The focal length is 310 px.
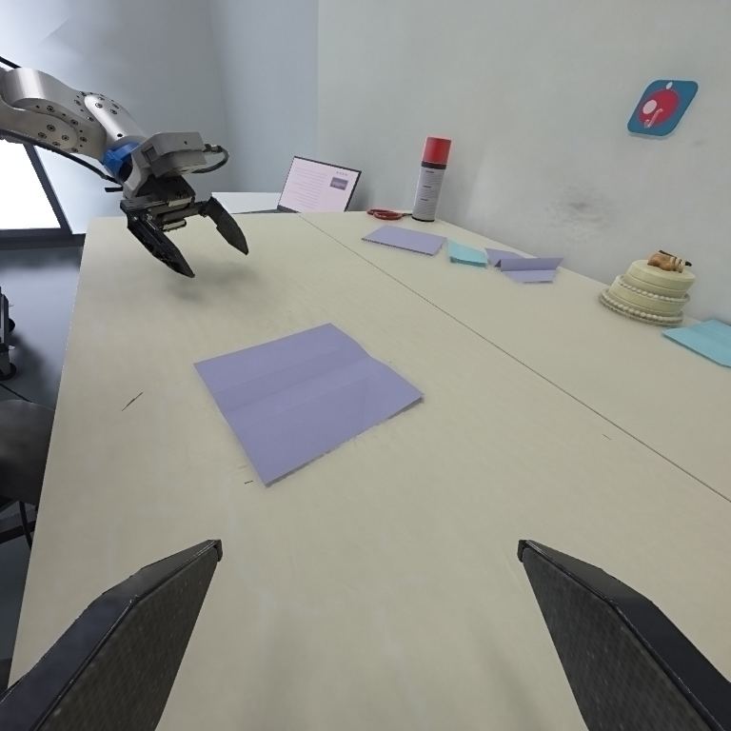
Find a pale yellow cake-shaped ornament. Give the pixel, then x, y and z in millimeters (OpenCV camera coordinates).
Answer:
(661, 299), at (412, -92, 438)

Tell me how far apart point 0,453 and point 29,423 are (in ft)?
0.129

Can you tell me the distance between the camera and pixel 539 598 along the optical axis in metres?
0.075

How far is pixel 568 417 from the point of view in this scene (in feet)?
0.908

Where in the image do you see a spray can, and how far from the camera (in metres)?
[430,186], 0.768 metres

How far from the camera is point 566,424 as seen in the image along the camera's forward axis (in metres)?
0.269

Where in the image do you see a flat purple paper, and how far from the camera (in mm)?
[401,237], 663 mm

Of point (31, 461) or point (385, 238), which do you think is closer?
point (31, 461)

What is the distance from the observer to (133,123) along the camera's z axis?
1.128 ft

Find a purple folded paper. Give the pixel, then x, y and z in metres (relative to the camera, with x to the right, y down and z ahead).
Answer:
(508,264), at (0.259, -0.183, 0.569)

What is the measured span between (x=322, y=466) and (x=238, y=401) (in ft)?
0.295

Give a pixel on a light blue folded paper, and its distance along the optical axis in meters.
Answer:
(467, 256), 0.595 meters

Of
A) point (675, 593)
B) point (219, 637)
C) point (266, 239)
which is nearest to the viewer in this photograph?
point (219, 637)

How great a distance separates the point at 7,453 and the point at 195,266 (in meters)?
0.286

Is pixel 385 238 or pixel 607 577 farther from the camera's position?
pixel 385 238

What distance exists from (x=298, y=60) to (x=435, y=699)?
1854mm

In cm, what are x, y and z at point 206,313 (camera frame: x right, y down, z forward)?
(-17.8, -5.8, 35.1)

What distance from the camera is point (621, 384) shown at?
0.326 meters

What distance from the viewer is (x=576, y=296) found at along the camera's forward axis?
0.511m

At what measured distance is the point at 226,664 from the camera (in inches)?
5.19

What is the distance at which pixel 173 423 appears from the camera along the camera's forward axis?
0.228m

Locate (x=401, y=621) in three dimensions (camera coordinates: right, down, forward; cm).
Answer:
(1.7, 12.2, 15.0)
